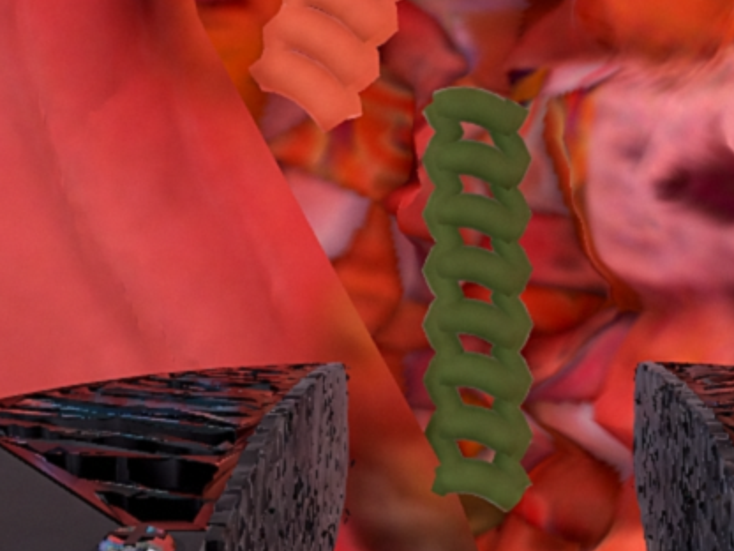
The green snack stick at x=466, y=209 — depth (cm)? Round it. roughly 26 cm
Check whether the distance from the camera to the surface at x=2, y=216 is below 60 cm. yes
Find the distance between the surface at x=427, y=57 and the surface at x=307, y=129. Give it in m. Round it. roughly 0.02 m
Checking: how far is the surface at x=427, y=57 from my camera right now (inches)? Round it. roughly 11 in
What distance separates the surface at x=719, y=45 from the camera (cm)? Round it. roughly 27 cm
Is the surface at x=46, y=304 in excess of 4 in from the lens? yes
